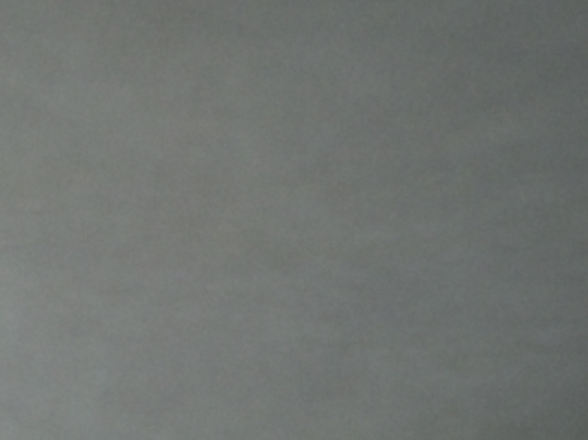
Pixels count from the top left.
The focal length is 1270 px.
Of the spot at pixel [421, 405] and the spot at pixel [43, 4], the camera is closer to the spot at pixel [43, 4].
Of the two, the spot at pixel [439, 295] and the spot at pixel [152, 183], the farther is the spot at pixel [439, 295].
The spot at pixel [411, 229] appears at a camera distance of 41.8 centimetres.
The spot at pixel [371, 150] is at a depth of 35.7 centimetres.
